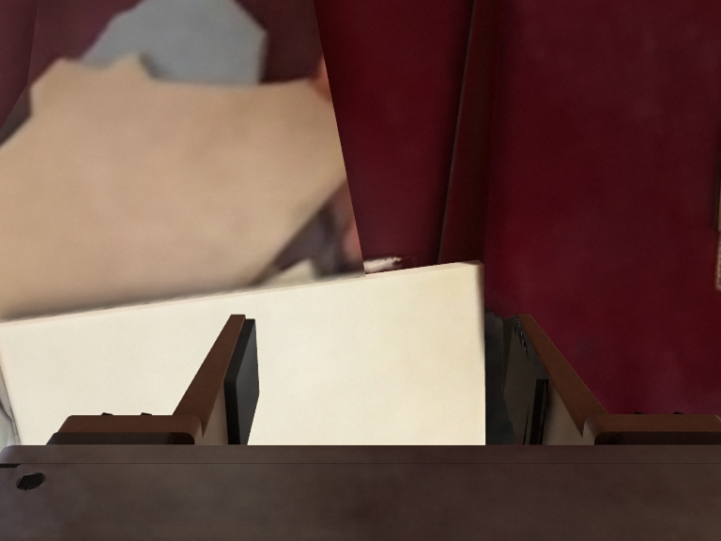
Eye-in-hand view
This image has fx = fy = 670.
Could you check if the surface at (147, 207) is closer to the camera than 10 cm?
(a) Yes
(b) No
Answer: (b)
What's the depth to the surface at (394, 413)?
(a) 59.6 cm
(b) 24.1 cm
(c) 37.9 cm
Answer: (b)
The surface at (562, 536) or the surface at (132, 416): which one is farther away from the camera?
(a) the surface at (562, 536)
(b) the surface at (132, 416)
Answer: (b)
